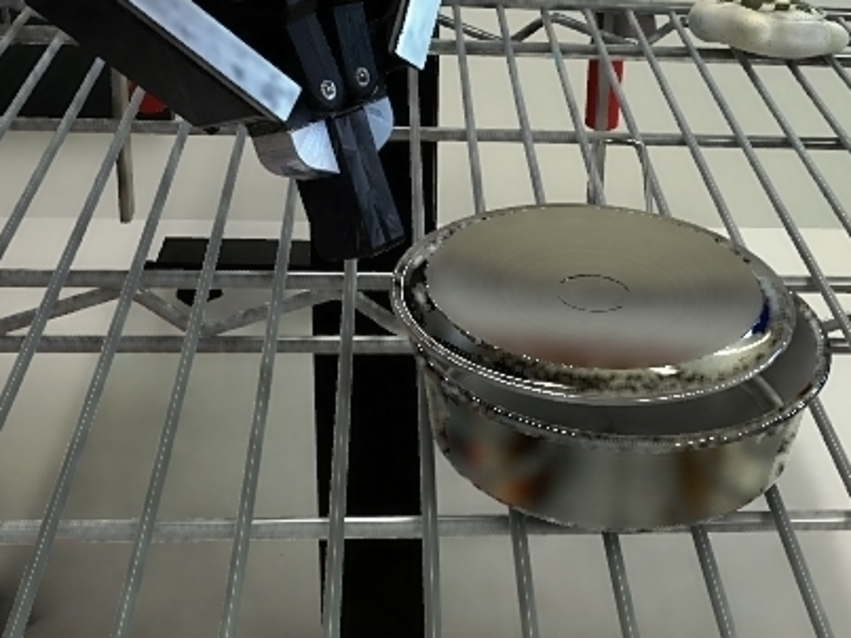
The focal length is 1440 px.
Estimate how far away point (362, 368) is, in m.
0.999
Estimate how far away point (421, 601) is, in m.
1.099
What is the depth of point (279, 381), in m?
1.680
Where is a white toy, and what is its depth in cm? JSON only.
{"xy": [733, 24], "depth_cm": 59.8}
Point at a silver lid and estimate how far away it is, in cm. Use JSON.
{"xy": [547, 284], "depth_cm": 35.4}
